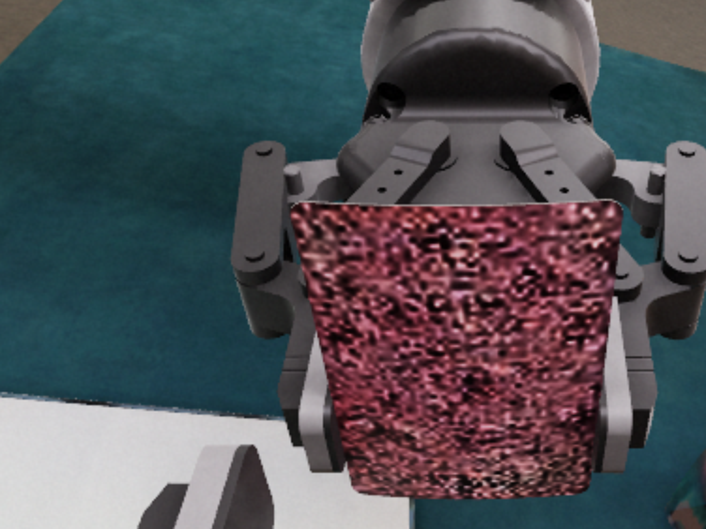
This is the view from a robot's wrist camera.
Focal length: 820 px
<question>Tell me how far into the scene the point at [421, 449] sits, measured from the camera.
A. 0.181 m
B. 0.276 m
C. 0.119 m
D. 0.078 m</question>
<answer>A</answer>
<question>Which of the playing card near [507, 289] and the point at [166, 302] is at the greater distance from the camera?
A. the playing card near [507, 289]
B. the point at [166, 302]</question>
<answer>B</answer>
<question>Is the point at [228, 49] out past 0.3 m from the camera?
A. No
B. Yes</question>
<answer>B</answer>
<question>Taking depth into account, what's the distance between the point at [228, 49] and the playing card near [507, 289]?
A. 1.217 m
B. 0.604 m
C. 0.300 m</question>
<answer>B</answer>
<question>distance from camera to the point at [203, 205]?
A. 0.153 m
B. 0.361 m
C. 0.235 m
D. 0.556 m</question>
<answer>D</answer>
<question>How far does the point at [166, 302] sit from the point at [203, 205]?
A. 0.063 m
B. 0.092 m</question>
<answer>B</answer>
